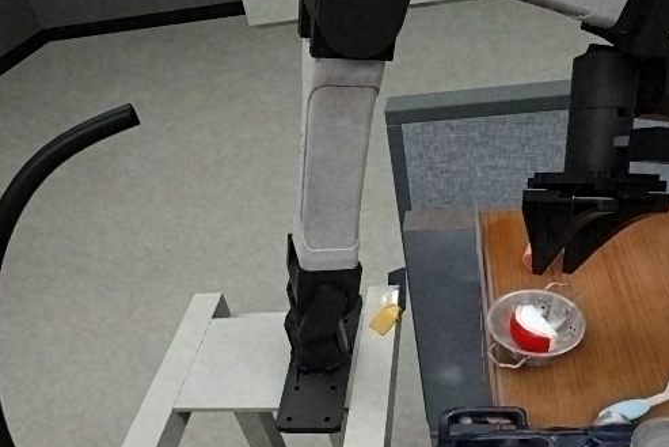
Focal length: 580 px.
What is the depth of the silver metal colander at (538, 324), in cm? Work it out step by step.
Actual size ≈ 9.8 cm
Endpoints: (490, 332), (584, 317)
Size in the image = sqrt((584 - 490)^2 + (332 - 317)^2) = 95 px
Depth = focal length * actual size / size in the image = 580 * 9.8 / 95 = 59.8 cm
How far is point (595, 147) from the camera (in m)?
0.52
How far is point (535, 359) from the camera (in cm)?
61.2
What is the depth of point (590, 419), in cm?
55.4
